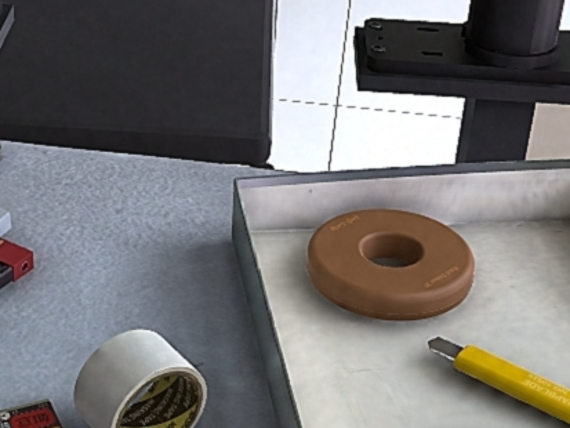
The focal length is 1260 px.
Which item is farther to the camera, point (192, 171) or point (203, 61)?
point (203, 61)

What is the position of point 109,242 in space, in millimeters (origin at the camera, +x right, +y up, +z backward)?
(-97, -16, -695)

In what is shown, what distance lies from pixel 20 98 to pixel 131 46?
145 millimetres

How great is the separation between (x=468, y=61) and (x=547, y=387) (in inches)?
12.86

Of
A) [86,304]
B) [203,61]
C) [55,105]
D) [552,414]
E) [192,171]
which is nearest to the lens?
[552,414]

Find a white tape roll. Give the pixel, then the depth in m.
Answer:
(113, 373), 0.533 m

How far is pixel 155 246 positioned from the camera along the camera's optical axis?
69.5 centimetres

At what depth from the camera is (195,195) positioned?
2.436 ft

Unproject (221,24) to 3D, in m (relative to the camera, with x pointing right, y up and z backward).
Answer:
(-0.062, 0.186, -1.237)

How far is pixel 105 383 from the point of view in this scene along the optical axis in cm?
53.3

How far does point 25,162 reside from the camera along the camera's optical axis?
0.761 metres

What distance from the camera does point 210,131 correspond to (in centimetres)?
105.4

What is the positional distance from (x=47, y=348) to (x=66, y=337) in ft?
0.041

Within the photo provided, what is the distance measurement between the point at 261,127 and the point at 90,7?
0.287 meters

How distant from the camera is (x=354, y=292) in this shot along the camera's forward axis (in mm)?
635

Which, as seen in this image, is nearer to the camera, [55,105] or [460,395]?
[460,395]

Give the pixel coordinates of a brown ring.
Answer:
(446, 258)

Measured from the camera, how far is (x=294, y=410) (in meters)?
0.529

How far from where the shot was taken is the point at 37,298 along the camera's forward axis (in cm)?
64.7

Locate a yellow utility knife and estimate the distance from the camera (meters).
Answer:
(485, 361), 0.598 meters
